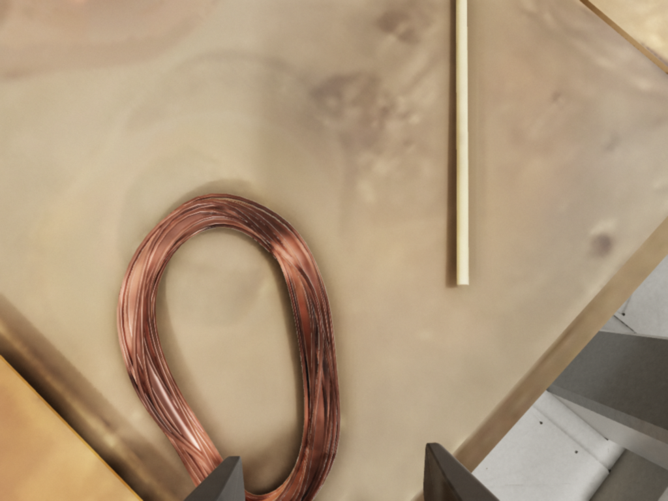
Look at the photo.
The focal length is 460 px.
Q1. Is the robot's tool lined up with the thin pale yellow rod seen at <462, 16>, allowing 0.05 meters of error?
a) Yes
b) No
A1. b

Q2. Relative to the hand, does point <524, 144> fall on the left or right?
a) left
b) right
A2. b

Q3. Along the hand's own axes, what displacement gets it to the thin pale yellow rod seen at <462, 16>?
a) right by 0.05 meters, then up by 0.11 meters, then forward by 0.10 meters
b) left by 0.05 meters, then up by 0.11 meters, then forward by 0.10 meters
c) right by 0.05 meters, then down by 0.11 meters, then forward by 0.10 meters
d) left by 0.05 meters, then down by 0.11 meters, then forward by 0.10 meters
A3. a

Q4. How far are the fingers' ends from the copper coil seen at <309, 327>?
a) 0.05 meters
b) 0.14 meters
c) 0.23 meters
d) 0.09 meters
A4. a

